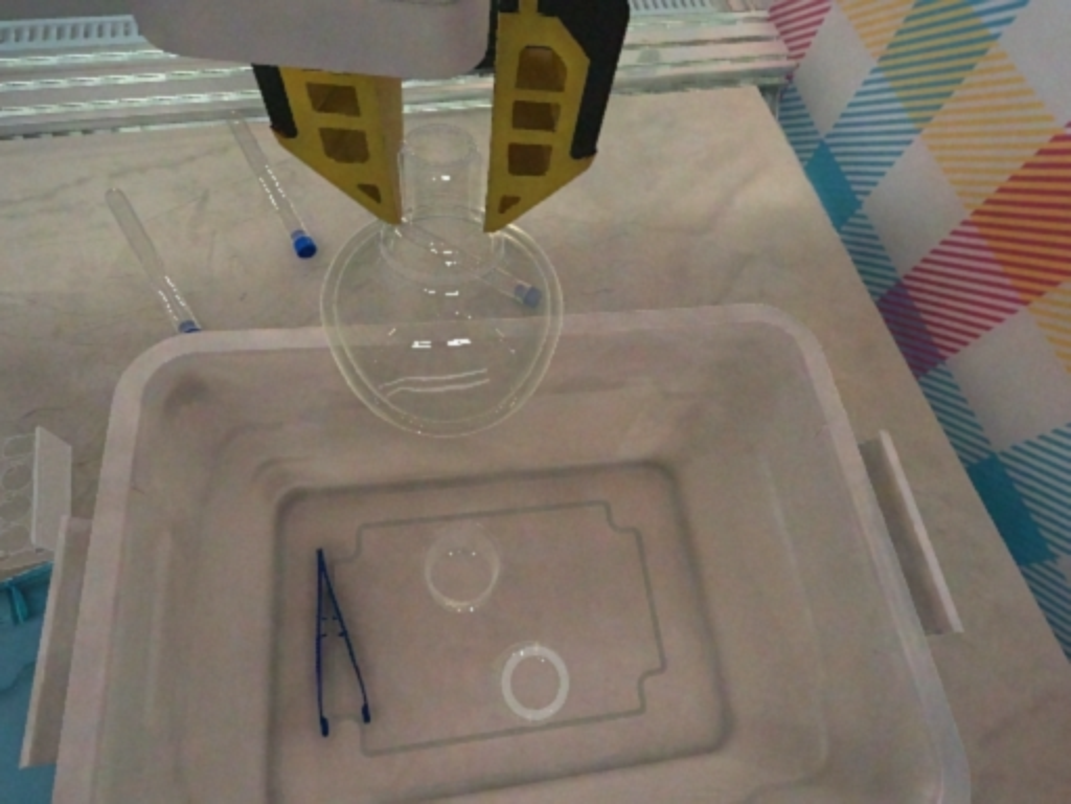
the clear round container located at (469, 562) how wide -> ~0.048 meters
